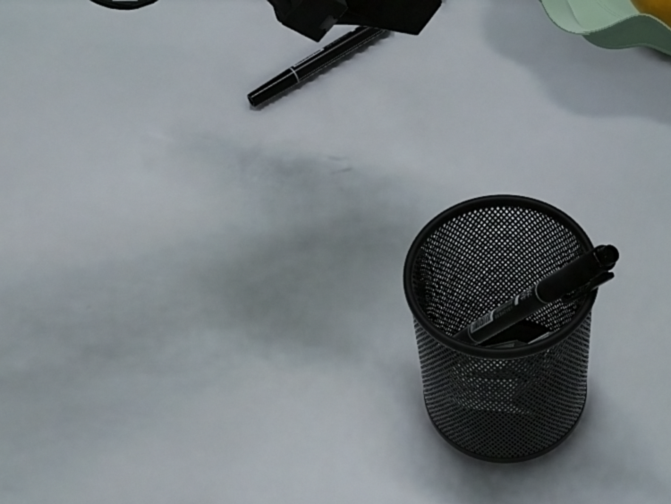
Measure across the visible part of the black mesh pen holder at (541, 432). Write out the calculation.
Real span ≈ 12.8 cm
Edges: (490, 195), (520, 461)
Apparent span = √((520 - 490)² + (461 - 195)²) = 268 px
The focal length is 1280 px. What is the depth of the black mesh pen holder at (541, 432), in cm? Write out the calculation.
Depth = focal length × real span / apparent span = 1280 × 12.8 / 268 = 61.1 cm
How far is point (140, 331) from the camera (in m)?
0.673
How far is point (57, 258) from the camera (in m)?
0.705
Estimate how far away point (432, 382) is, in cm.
58.0
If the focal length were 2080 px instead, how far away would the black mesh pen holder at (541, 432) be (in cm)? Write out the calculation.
Depth = focal length × real span / apparent span = 2080 × 12.8 / 268 = 99.3 cm
